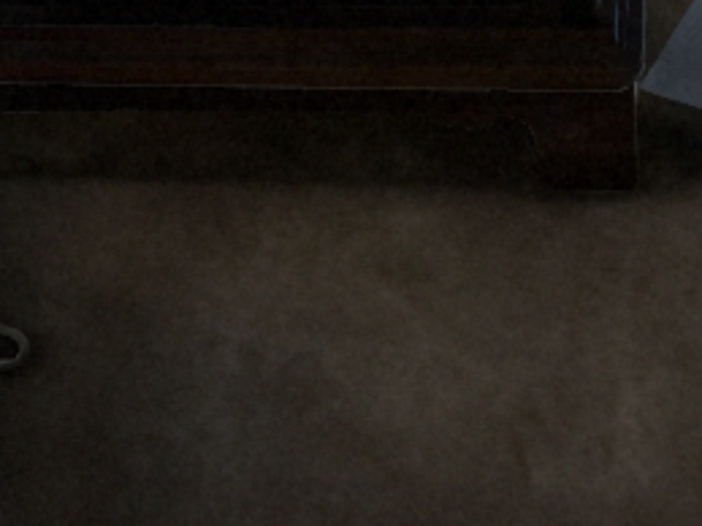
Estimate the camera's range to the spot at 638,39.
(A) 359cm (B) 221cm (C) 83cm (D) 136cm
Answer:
C
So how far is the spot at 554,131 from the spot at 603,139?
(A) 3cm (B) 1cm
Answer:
A
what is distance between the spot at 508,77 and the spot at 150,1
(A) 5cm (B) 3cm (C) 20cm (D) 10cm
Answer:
C
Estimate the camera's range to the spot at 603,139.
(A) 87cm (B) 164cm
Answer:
A
